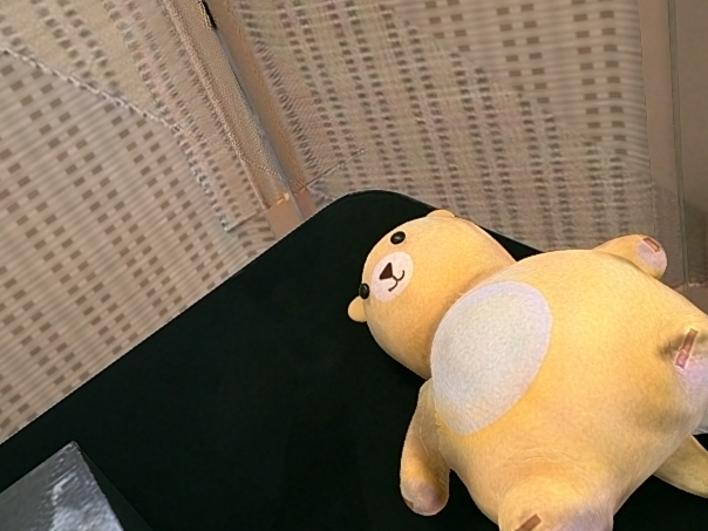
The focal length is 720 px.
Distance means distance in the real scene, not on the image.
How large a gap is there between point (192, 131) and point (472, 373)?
655 mm

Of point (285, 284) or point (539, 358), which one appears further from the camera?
point (285, 284)

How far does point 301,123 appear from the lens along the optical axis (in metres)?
0.904

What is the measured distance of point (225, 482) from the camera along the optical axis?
420 mm

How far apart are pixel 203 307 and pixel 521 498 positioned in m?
0.348

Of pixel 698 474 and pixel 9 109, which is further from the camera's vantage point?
pixel 9 109

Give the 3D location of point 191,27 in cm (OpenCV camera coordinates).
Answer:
(-17.9, -26.2, 79.2)

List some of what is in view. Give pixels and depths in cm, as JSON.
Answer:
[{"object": "yellow plush toy", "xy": [563, 376], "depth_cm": 28.2}]

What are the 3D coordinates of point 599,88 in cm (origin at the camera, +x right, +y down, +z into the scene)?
(24.6, -17.7, 72.1)

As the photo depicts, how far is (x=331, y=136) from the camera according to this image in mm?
916

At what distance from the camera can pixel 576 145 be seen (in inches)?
30.56

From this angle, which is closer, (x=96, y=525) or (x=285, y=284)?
(x=96, y=525)

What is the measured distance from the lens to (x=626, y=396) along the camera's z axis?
28.4 cm

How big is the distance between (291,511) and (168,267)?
56.4cm

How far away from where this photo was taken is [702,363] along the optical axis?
29.3 cm

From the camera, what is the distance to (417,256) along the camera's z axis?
379 mm

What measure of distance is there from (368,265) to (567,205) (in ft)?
1.642

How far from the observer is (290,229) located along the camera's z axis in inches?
38.14
